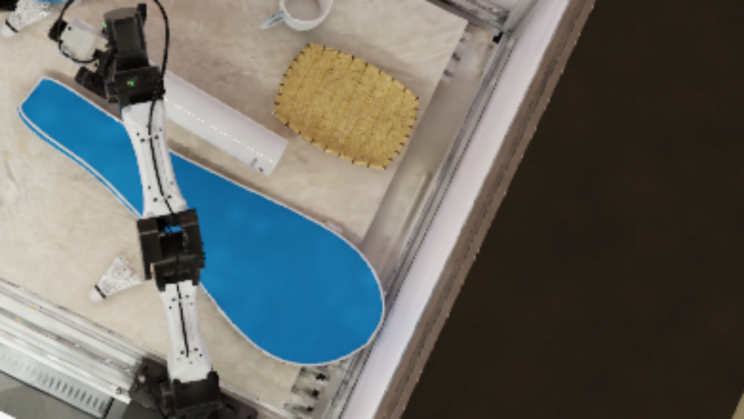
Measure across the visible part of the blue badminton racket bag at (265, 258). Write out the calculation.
Real span ≈ 21.3 cm
Edge pixels: (234, 329), (289, 207)
Apparent span = sqrt((289 - 234)^2 + (329 - 207)^2) = 134 px
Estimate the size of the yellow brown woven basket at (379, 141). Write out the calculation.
Real span ≈ 21.9 cm
Edge pixels: (283, 75), (406, 136)
Apparent span = sqrt((406 - 283)^2 + (136 - 75)^2) = 137 px
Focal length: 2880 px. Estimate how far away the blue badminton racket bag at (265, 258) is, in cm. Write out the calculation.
Distance = focal length * real span / apparent span = 2880 * 21.3 / 134 = 457.8 cm
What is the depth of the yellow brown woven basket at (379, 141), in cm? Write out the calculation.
Distance = focal length * real span / apparent span = 2880 * 21.9 / 137 = 460.4 cm
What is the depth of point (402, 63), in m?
4.631
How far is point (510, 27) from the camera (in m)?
4.676
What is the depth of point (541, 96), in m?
3.659
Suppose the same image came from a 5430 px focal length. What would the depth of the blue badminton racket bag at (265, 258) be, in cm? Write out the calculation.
Distance = focal length * real span / apparent span = 5430 * 21.3 / 134 = 863.1 cm
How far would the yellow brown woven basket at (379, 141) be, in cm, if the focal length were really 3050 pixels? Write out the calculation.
Distance = focal length * real span / apparent span = 3050 * 21.9 / 137 = 487.6 cm
